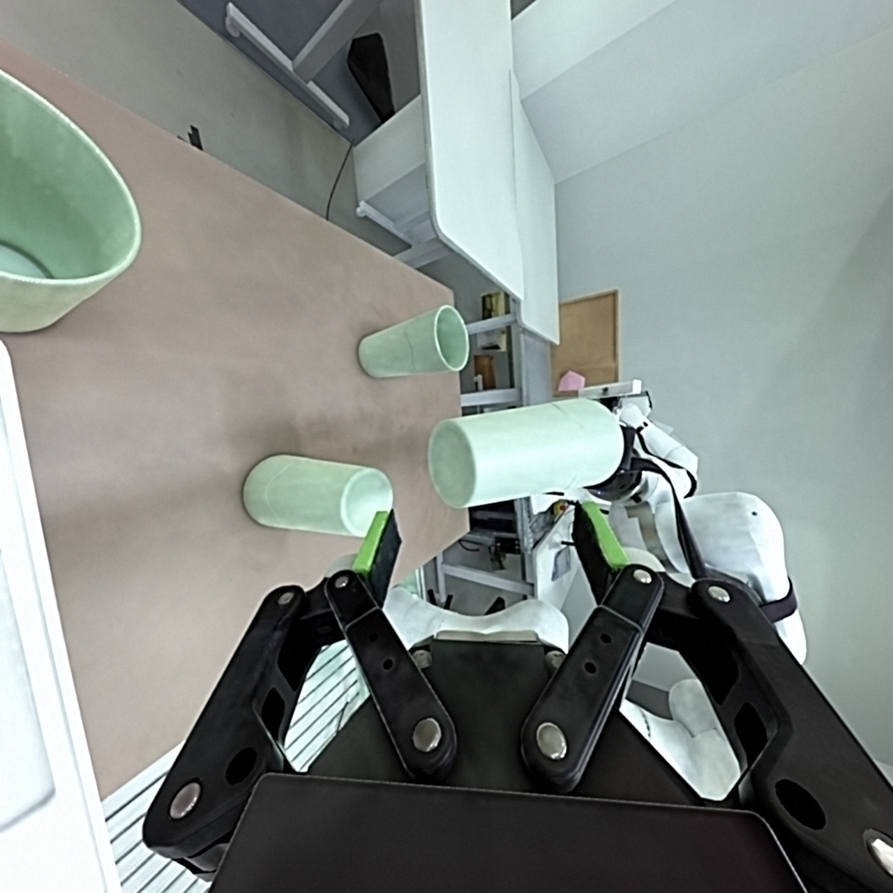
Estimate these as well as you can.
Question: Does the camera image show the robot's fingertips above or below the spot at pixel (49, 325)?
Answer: below

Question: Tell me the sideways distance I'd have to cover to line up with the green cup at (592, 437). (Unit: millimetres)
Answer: 95 millimetres to the right

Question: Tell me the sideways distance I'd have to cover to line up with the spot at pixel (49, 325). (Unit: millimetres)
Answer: 336 millimetres to the left

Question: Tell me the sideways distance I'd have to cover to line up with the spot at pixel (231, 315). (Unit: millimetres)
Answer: 278 millimetres to the left

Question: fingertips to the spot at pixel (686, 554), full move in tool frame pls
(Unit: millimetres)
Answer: 258 millimetres to the right / 181 millimetres down / 163 millimetres forward

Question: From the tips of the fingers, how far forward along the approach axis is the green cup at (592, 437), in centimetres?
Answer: 11 centimetres

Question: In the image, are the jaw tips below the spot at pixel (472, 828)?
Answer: no

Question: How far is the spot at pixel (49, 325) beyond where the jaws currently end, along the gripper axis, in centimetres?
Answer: 10 centimetres

